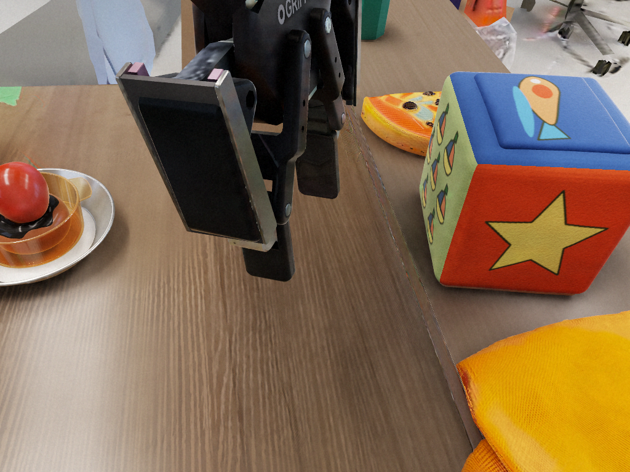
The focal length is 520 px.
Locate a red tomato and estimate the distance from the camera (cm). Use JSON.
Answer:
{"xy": [15, 198], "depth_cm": 38.5}

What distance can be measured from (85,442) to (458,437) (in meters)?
0.240

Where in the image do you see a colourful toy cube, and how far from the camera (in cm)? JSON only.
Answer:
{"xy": [507, 216], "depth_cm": 22.2}

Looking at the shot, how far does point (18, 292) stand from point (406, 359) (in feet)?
0.994

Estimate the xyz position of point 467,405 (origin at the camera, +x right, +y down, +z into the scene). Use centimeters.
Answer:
(6.5, 7.3, 22.1)

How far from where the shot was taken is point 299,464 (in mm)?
323

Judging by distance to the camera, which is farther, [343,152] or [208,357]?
[343,152]

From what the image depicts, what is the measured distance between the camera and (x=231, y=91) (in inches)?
5.48

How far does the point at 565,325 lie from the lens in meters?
0.226

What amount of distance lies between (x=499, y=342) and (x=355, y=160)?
0.346m

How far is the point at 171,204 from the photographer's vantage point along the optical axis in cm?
48.1

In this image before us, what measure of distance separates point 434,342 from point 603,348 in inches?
2.85

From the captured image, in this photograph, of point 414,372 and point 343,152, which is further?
point 343,152

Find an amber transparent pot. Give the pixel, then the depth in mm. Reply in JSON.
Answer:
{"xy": [58, 243], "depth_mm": 407}

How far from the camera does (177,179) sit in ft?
0.539

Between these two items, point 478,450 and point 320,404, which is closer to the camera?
point 478,450

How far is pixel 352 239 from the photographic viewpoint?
1.522 feet

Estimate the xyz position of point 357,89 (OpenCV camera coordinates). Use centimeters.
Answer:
(2.1, -7.3, 25.6)

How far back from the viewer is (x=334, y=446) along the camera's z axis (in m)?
0.332

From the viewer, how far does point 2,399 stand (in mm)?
340
